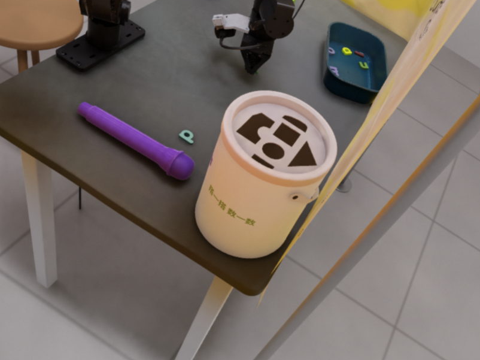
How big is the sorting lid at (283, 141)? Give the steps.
Real span ≈ 17.7 cm
Edge pixels: (225, 112), (332, 165)
Span in the image = sqrt((332 - 225)^2 + (165 - 112)^2) = 119 px
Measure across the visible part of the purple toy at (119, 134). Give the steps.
Real span ≈ 24.3 cm
Edge pixels: (77, 112), (192, 172)
Span in the image = sqrt((192 - 77)^2 + (172 - 112)^2) = 130 px
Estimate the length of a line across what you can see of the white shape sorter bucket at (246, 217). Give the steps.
Real span ≈ 16.5 cm
Edge pixels: (202, 184), (295, 222)
Span in the image = sqrt((295 - 202)^2 + (222 - 184)^2) = 100 px
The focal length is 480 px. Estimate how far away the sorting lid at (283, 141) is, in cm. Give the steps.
Distance = focal length * real span / span in the image = 480 * 17.7 / 119 = 71.4 cm
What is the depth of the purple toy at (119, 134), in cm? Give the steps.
Distance = focal length * real span / span in the image = 480 * 24.3 / 130 = 89.7 cm
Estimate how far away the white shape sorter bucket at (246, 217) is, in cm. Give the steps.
Distance = focal length * real span / span in the image = 480 * 16.5 / 100 = 79.2 cm
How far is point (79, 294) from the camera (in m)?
1.43
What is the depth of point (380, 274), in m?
1.87
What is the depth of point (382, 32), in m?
1.48
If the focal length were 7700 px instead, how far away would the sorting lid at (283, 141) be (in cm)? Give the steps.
Distance = focal length * real span / span in the image = 7700 * 17.7 / 119 = 1145.3 cm
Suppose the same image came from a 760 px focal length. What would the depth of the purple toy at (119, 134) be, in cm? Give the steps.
Distance = focal length * real span / span in the image = 760 * 24.3 / 130 = 142.1 cm
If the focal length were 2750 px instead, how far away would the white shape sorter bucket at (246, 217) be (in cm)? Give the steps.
Distance = focal length * real span / span in the image = 2750 * 16.5 / 100 = 453.8 cm
